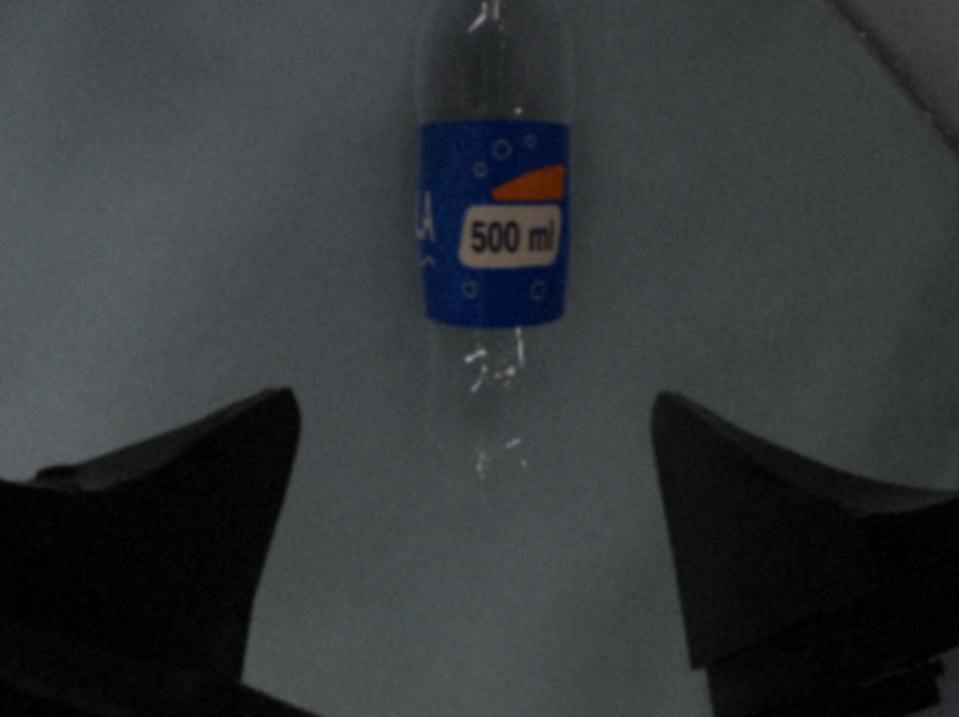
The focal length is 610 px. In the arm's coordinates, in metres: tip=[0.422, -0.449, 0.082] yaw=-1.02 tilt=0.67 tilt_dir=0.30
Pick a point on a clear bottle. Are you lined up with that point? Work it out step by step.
Clear bottle: pixel (525, 78)
Where the gripper would land if it went straight down: (429, 306)
Error right in the picture ~ 0.029 m
Error up in the picture ~ 0.081 m
Picture right, in the arm's axes = (cos(yaw), sin(yaw)) = (cos(-1.02), sin(-1.02)) = (0.523, -0.852)
Picture up, in the arm's axes = (-sin(yaw), cos(yaw)) = (0.852, 0.523)
Move = error right * picture right + error up * picture up = 0.029 * (0.523, -0.852) + 0.081 * (0.852, 0.523) = (0.084, 0.018) m
Target = tip + move = (0.422, -0.449) + (0.084, 0.018) = (0.506, -0.431) m
Distance to move = sqrt(0.084**2 + 0.018**2) = 0.086 m
Lined up (within 0.02 m)? 0.086 >= 0.02, so no
